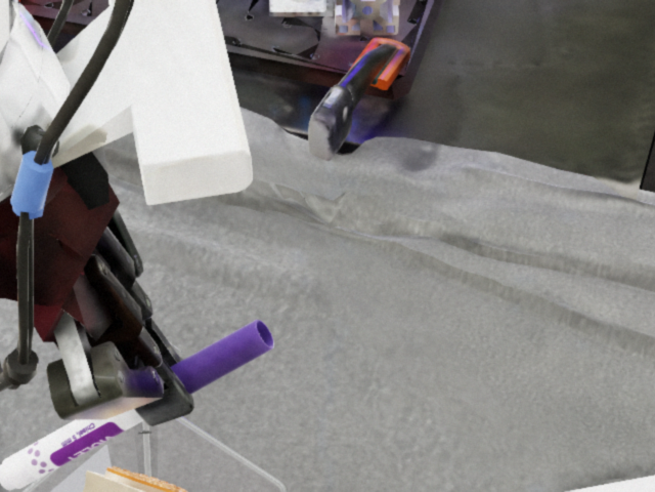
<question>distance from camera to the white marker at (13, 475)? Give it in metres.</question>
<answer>From where the picture was taken, the white marker at (13, 475) is about 1.03 metres away.</answer>
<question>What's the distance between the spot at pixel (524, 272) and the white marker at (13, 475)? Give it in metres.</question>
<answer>The vector from the spot at pixel (524, 272) to the white marker at (13, 475) has a length of 0.45 metres.</answer>
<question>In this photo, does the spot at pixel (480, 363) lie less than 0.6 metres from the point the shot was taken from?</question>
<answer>No.</answer>
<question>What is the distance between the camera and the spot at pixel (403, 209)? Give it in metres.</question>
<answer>The spot at pixel (403, 209) lies at roughly 1.43 metres from the camera.</answer>
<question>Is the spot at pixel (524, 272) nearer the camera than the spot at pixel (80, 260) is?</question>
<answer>No.</answer>
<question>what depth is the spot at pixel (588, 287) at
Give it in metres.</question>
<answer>From the lens, the spot at pixel (588, 287) is about 1.39 metres away.</answer>
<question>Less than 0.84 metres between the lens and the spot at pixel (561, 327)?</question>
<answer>No.</answer>
